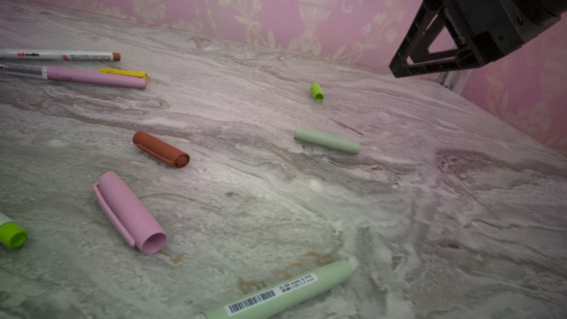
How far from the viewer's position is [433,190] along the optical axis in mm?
295

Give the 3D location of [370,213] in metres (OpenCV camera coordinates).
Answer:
(0.060, 0.037, 0.242)

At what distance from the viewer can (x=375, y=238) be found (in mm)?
219

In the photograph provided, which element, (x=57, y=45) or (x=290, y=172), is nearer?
(x=290, y=172)

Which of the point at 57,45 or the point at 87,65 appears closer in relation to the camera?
the point at 87,65

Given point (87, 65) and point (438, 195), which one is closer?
point (438, 195)

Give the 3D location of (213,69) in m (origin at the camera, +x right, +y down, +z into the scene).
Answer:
(-0.089, -0.114, 0.446)

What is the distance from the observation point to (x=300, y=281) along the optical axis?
160 mm

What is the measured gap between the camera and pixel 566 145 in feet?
1.740

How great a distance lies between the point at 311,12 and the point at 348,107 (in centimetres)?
28.0

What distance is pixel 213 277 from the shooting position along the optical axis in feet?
0.542

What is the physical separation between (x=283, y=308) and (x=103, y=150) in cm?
16.2

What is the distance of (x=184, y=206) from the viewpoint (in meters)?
0.204

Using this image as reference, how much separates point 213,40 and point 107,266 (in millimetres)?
496

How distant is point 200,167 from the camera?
244 mm

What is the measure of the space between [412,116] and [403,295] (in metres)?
0.333

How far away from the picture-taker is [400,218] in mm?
246
